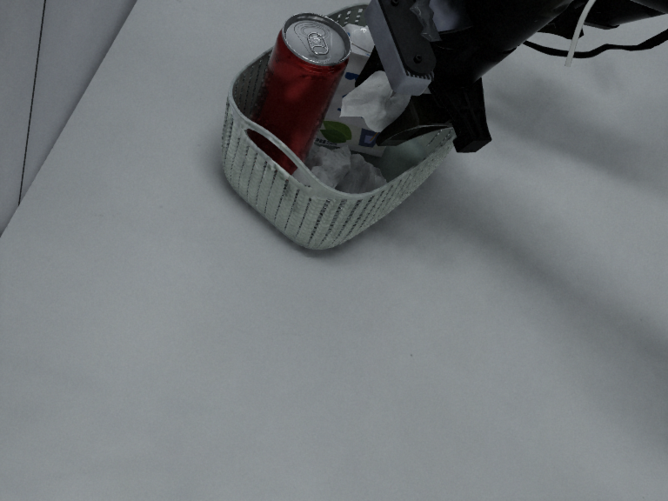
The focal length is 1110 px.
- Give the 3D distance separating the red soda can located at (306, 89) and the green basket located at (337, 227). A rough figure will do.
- 11cm
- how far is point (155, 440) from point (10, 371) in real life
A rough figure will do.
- 11cm
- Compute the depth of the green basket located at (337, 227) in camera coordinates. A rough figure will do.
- 86cm
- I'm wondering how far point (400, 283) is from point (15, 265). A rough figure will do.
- 30cm
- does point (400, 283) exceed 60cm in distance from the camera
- yes
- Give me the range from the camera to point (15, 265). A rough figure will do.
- 81cm
